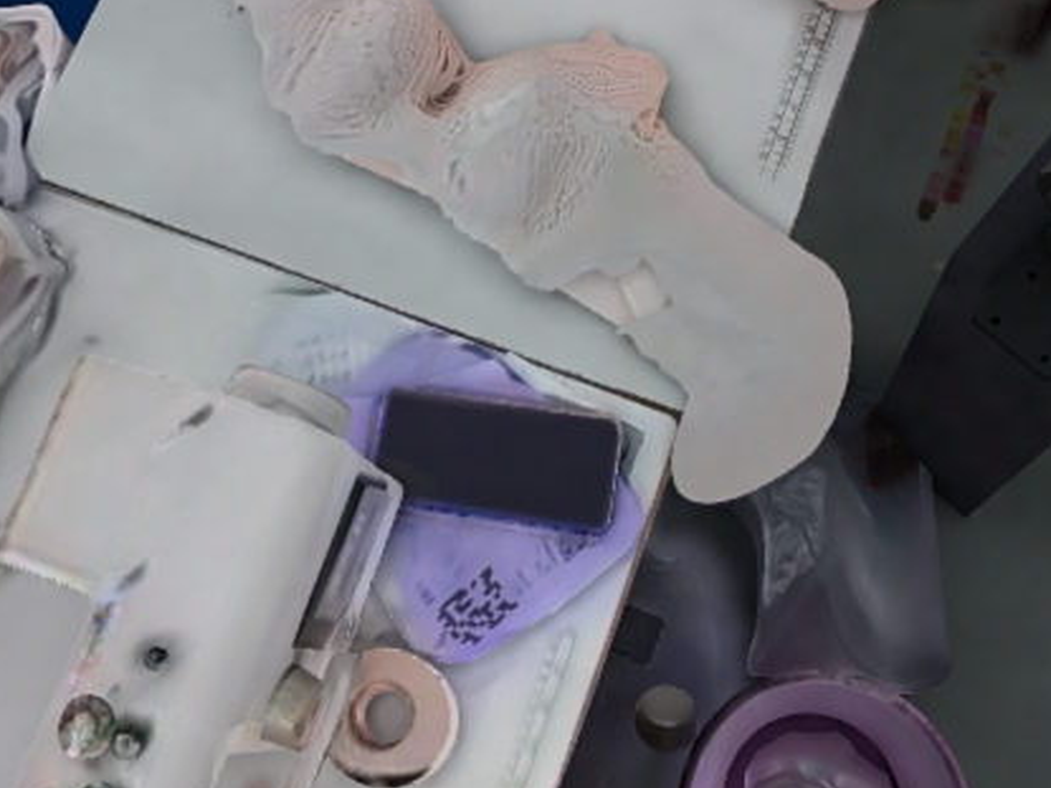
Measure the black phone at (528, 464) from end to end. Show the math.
Actual span ≈ 16.2 cm
Endpoints: (375, 441), (614, 478)
Span in the image = √((614 - 375)² + (478 - 441)²) = 242 px
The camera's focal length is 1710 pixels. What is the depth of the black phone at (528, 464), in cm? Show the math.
Depth = focal length · actual span / span in the image = 1710 · 16.2 / 242 = 114.5 cm
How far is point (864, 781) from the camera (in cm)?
173.6
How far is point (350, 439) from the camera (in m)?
1.150
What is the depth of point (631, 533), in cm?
111.7
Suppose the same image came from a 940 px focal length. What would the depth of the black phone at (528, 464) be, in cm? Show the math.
Depth = focal length · actual span / span in the image = 940 · 16.2 / 242 = 62.9 cm
